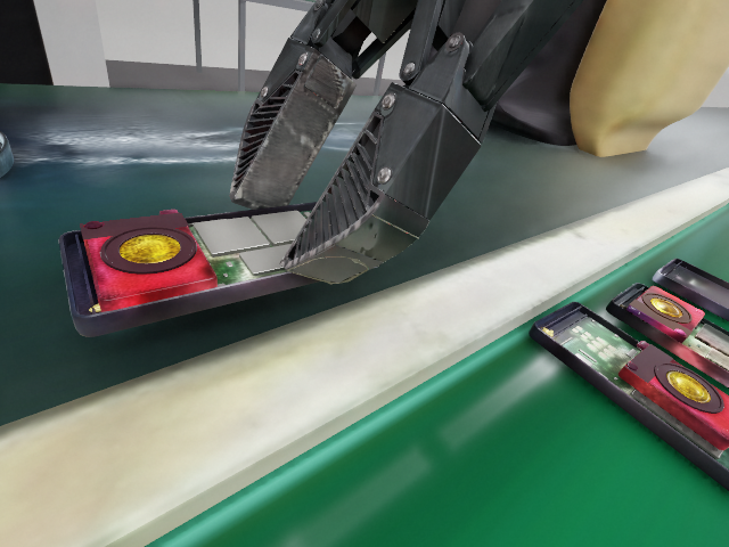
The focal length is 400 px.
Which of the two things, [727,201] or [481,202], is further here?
[727,201]

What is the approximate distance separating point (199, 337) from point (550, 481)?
5.86 inches

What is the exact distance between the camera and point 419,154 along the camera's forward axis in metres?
0.113

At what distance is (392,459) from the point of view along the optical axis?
0.147 m

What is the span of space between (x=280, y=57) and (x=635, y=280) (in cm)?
29.0

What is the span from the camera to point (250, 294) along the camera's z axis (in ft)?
0.455

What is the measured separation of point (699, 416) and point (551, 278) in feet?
0.349

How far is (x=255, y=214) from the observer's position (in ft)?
0.586

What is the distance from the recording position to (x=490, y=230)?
0.301m

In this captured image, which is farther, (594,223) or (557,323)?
(594,223)

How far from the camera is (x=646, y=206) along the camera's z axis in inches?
16.52

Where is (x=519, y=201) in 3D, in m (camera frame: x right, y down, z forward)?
(0.143, -0.066, 0.365)

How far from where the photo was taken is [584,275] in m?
0.269

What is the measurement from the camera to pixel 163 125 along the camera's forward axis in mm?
354

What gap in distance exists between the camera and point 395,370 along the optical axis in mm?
168

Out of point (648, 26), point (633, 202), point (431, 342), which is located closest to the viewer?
point (431, 342)

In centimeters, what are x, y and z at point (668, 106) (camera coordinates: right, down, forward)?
(39.3, -21.6, 51.5)

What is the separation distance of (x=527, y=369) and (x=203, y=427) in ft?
0.496

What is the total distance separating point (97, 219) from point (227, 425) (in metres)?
0.155

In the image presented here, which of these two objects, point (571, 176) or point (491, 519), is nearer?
point (491, 519)

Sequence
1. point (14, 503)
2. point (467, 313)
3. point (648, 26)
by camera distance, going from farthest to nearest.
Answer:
point (648, 26) > point (467, 313) > point (14, 503)

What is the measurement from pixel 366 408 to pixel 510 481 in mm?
60

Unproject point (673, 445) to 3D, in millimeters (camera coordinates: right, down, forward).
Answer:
(134, 75, 173)
